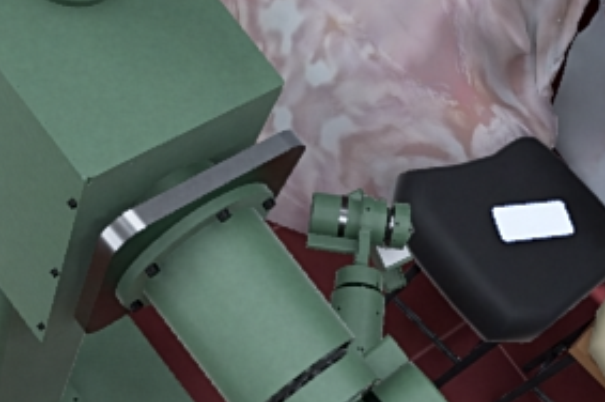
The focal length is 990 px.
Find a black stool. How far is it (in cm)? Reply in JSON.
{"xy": [539, 276], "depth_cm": 175.2}
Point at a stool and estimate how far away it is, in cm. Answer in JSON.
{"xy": [582, 345], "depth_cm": 183.5}
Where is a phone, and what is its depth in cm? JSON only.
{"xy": [541, 219], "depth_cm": 179.4}
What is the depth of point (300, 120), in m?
1.876
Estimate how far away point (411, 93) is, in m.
1.800
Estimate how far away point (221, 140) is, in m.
0.736
